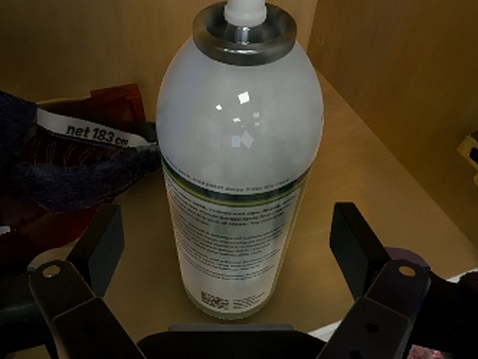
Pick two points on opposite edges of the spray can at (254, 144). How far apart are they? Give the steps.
Real size ~ 5.9 cm
Opposite edges: (155, 113), (313, 163)
Size in pixels = sqrt((313 - 155)**2 + (163 - 113)**2) = 166 px
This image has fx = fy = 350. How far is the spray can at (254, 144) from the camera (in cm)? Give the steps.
Depth = focal length * real size / size in pixels = 350 * 5.9 / 166 = 12.4 cm
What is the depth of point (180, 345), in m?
0.078
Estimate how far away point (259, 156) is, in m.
0.111
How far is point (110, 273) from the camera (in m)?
0.128
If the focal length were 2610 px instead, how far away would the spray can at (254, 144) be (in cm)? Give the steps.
Depth = focal length * real size / size in pixels = 2610 * 5.9 / 166 = 92.8 cm
